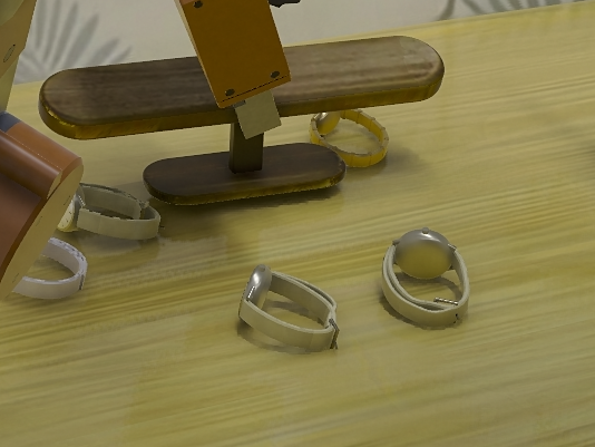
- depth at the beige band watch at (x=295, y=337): 39.2 in
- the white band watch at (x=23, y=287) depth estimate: 40.4 in
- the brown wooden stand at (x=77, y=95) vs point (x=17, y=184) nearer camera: point (x=17, y=184)
